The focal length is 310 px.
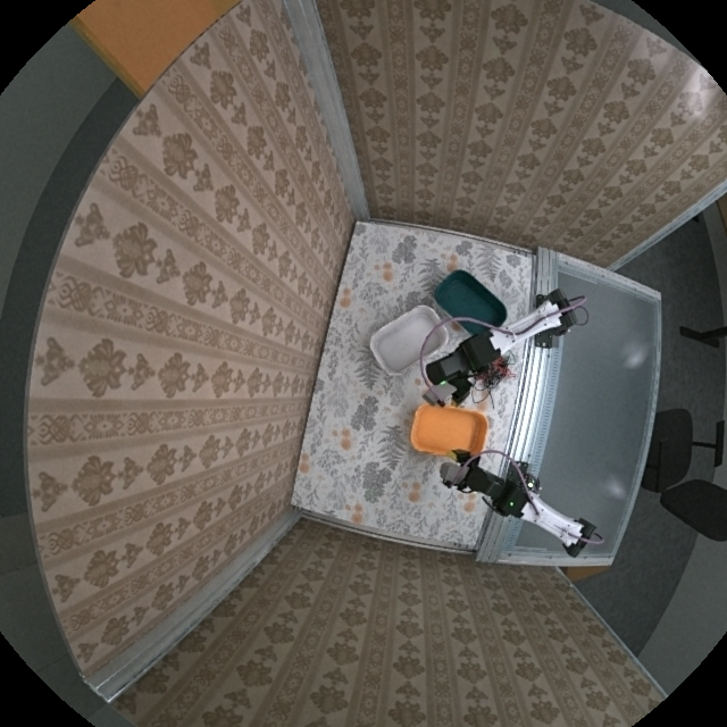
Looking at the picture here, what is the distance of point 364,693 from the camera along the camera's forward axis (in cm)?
33.8

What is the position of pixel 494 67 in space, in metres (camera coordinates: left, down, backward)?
(-0.268, -0.604, -0.388)

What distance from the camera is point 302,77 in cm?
47.1

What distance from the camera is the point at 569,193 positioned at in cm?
68.9

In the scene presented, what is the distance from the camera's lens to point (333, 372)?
1086 mm

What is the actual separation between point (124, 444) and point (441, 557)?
1.072 metres

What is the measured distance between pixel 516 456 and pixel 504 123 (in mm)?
1024

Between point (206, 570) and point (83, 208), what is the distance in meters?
0.702

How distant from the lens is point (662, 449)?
36.94 inches

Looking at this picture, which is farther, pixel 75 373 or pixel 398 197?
pixel 398 197

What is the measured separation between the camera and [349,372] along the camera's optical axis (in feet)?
3.538

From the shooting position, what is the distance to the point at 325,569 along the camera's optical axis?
778 millimetres

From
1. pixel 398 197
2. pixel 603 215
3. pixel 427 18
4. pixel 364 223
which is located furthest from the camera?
pixel 364 223

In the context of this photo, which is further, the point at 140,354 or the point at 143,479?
the point at 143,479

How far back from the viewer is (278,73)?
0.394 metres

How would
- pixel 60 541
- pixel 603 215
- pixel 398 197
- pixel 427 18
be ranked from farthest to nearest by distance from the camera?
pixel 398 197, pixel 603 215, pixel 427 18, pixel 60 541

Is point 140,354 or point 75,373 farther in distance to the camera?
point 140,354

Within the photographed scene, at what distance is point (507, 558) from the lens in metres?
0.932

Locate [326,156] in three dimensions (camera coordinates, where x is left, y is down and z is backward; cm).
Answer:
(10.4, -58.2, -73.6)

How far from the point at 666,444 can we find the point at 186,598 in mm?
1868

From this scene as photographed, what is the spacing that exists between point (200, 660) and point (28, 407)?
20.49 inches

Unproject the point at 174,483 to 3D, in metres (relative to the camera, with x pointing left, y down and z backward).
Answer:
(0.311, 0.197, -0.421)

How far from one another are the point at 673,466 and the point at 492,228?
170.7 cm
